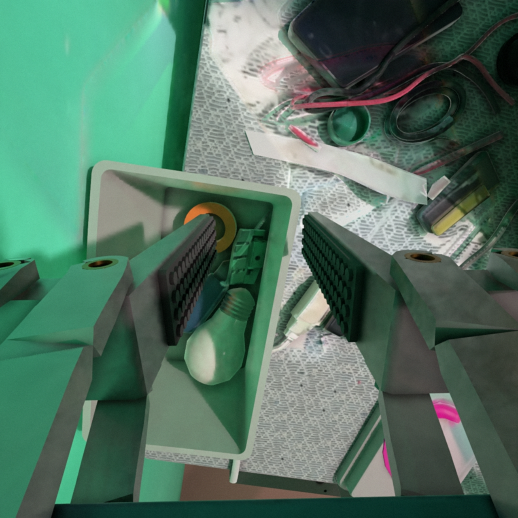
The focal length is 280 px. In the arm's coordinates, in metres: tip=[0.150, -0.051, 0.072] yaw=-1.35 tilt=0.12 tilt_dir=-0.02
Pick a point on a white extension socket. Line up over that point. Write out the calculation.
White extension socket: at (312, 311)
Spot straight below the gripper: (254, 221)
Gap right in the picture: about 0.045 m
Gap up in the picture: about -0.074 m
Picture right, in the arm's axes = (cos(yaw), sin(yaw)) = (cos(-1.35), sin(-1.35)) = (0.219, -0.976)
Picture up, in the arm's axes = (-sin(yaw), cos(yaw)) = (0.976, 0.219)
Move = gap right * picture right + gap up * picture up = 0.045 * (0.219, -0.976) + (-0.074) * (0.976, 0.219) = (-0.062, -0.060) m
Target = tip + move = (0.150, -0.051) + (-0.062, -0.060) = (0.088, -0.111) m
Length of the move = sqrt((-0.062)^2 + (-0.060)^2) = 0.086 m
Lined up before moving (within 0.02 m)? 0.086 >= 0.02, so no
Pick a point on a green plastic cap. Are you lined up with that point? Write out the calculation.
Green plastic cap: at (348, 131)
Spot straight below the gripper: (254, 221)
Gap right in the picture: about 0.075 m
Gap up in the picture: about 0.069 m
Picture right, in the arm's axes = (cos(yaw), sin(yaw)) = (cos(-1.35), sin(-1.35)) = (0.219, -0.976)
Picture up, in the arm's axes = (-sin(yaw), cos(yaw)) = (0.976, 0.219)
Move = gap right * picture right + gap up * picture up = 0.075 * (0.219, -0.976) + 0.069 * (0.976, 0.219) = (0.084, -0.058) m
Target = tip + move = (0.150, -0.051) + (0.084, -0.058) = (0.234, -0.109) m
Length of the move = sqrt(0.084^2 + (-0.058)^2) = 0.102 m
Lined up (within 0.02 m)? 0.102 >= 0.02, so no
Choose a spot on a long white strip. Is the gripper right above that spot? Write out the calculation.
Long white strip: at (329, 155)
Spot straight below the gripper: (254, 221)
Gap right in the picture: about 0.061 m
Gap up in the picture: about 0.051 m
Picture right, in the arm's axes = (cos(yaw), sin(yaw)) = (cos(-1.35), sin(-1.35)) = (0.219, -0.976)
Picture up, in the arm's axes = (-sin(yaw), cos(yaw)) = (0.976, 0.219)
Move = gap right * picture right + gap up * picture up = 0.061 * (0.219, -0.976) + 0.051 * (0.976, 0.219) = (0.063, -0.048) m
Target = tip + move = (0.150, -0.051) + (0.063, -0.048) = (0.213, -0.099) m
Length of the move = sqrt(0.063^2 + (-0.048)^2) = 0.079 m
Lined up (within 0.02 m)? 0.079 >= 0.02, so no
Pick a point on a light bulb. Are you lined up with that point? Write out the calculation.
Light bulb: at (222, 334)
Spot straight below the gripper: (254, 221)
Gap right in the picture: about -0.028 m
Gap up in the picture: about -0.082 m
Picture right, in the arm's axes = (cos(yaw), sin(yaw)) = (cos(-1.35), sin(-1.35)) = (0.219, -0.976)
Picture up, in the arm's axes = (-sin(yaw), cos(yaw)) = (0.976, 0.219)
Move = gap right * picture right + gap up * picture up = -0.028 * (0.219, -0.976) + (-0.082) * (0.976, 0.219) = (-0.086, 0.009) m
Target = tip + move = (0.150, -0.051) + (-0.086, 0.009) = (0.064, -0.042) m
Length of the move = sqrt((-0.086)^2 + 0.009^2) = 0.086 m
Lined up (within 0.02 m)? 0.086 >= 0.02, so no
